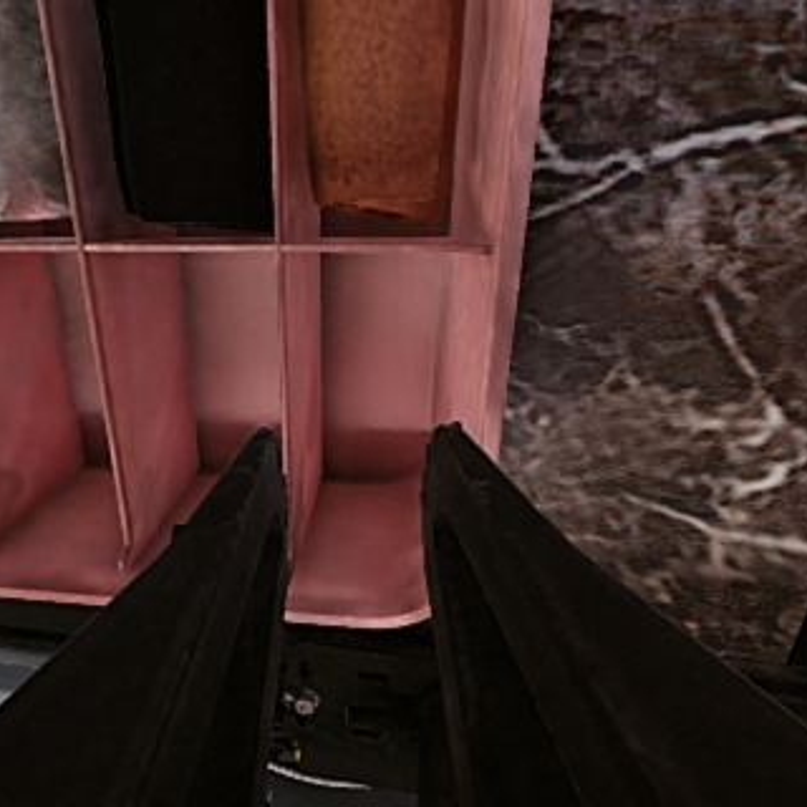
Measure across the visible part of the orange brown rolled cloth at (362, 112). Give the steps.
Physical size ≈ 4.4 cm
Edge pixels: (302, 112), (456, 112)
Apparent size = 456 - 302 = 154 px
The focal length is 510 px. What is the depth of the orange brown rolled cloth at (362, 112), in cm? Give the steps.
Depth = focal length × physical size / apparent size = 510 × 4.4 / 154 = 14.6 cm
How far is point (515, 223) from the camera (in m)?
0.121
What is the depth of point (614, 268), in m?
0.199
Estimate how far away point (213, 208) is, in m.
0.148
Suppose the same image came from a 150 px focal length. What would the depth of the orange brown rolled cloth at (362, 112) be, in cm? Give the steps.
Depth = focal length × physical size / apparent size = 150 × 4.4 / 154 = 4.3 cm
